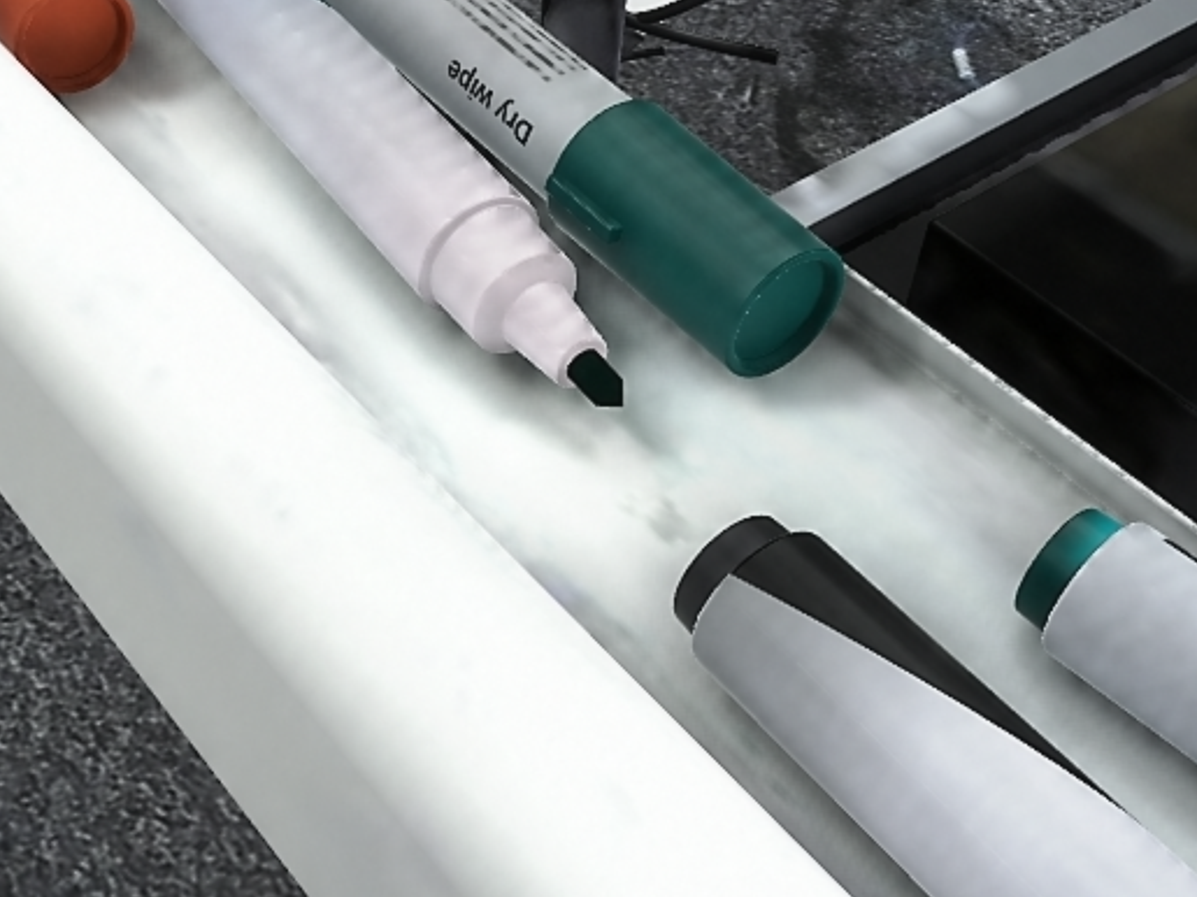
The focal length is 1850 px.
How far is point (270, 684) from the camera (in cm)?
17.9
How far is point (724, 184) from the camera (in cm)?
22.0
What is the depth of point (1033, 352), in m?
1.20
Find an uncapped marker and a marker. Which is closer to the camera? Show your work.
Uncapped marker: pixel (368, 108), depth ~ 23.4 cm
Marker: pixel (849, 663), depth ~ 17.1 cm
Comparison: 17.1 < 23.4
Answer: marker
